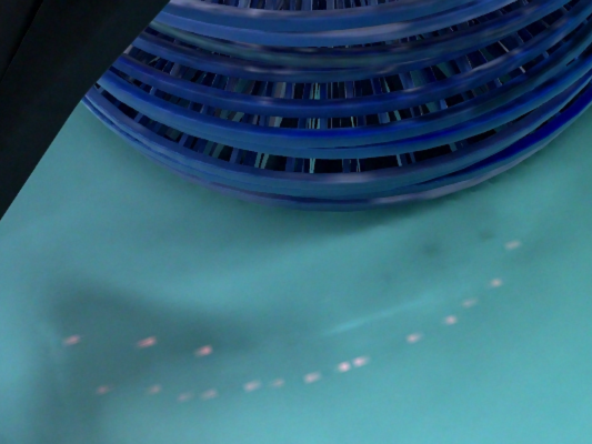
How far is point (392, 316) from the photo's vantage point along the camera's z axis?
23.9 centimetres

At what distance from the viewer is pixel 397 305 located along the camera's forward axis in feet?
0.79

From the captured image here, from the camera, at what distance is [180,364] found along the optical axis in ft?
0.78

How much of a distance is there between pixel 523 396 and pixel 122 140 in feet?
0.35

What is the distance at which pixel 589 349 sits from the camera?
23.3cm

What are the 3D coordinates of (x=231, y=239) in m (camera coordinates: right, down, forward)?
(-0.014, 0.004, 0.251)

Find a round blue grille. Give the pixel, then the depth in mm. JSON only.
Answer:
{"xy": [483, 103], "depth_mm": 227}

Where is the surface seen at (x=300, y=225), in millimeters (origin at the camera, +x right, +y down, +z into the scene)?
(1, 1, 252)

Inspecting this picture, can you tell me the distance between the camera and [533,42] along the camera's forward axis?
0.23m

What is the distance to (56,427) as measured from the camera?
23.2 centimetres

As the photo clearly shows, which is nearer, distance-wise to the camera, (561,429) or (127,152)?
(561,429)

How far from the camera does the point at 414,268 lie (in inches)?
9.63

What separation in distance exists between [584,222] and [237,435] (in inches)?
3.44

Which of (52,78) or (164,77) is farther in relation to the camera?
(164,77)

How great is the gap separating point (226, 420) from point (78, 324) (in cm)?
3.9

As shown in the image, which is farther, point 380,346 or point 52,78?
point 380,346

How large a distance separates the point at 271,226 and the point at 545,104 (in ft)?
0.21

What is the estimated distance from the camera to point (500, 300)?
0.786ft
